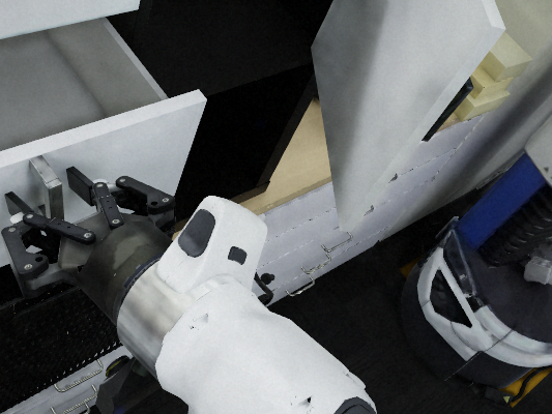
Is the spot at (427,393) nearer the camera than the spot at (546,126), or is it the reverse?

spot at (546,126)

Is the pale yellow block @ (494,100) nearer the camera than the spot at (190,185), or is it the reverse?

spot at (190,185)

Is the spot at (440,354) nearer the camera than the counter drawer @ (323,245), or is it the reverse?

counter drawer @ (323,245)

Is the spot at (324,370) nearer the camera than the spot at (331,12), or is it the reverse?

spot at (324,370)

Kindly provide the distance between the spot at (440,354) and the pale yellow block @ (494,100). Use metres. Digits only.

0.89

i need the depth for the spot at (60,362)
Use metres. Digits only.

0.92

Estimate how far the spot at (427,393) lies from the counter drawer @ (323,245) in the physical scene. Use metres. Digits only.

0.74

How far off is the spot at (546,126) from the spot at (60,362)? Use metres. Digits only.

1.38

